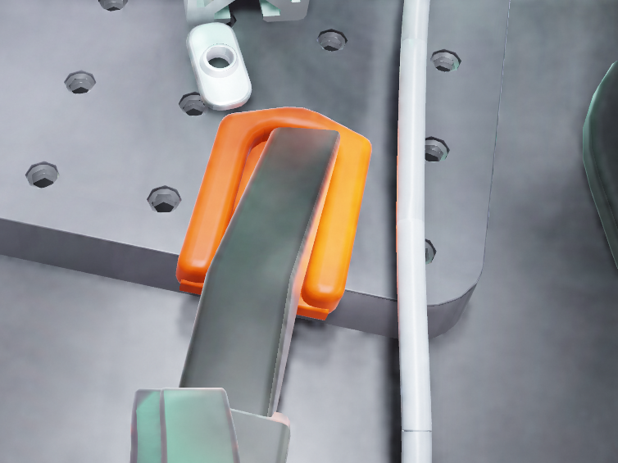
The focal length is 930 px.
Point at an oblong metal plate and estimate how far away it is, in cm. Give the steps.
Location: (215, 90)
Edges: (194, 73), (243, 59)
Apparent span = sqrt((243 - 194)**2 + (73 - 59)**2) = 51 px
Real span ~ 1.1 cm
Depth = focal length * real span / apparent span = 930 * 1.1 / 51 = 20.1 cm
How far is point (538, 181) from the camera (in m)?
0.204
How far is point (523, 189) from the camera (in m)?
0.203
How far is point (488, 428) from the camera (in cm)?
17.5
